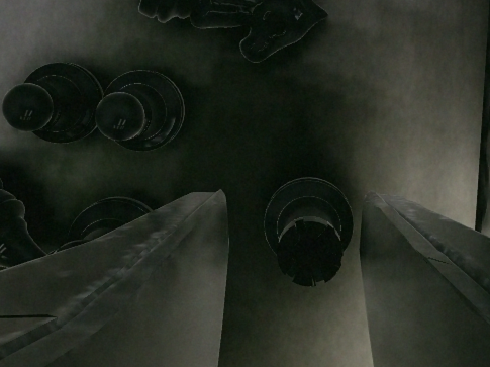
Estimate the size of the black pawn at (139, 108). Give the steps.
Actual size ≈ 1.6 cm
Opposite edges: (106, 89), (177, 131)
Apparent size = √((177 - 106)² + (131 - 89)²) = 82 px
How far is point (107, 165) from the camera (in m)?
0.145
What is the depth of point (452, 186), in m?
0.145
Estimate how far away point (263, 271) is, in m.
0.147
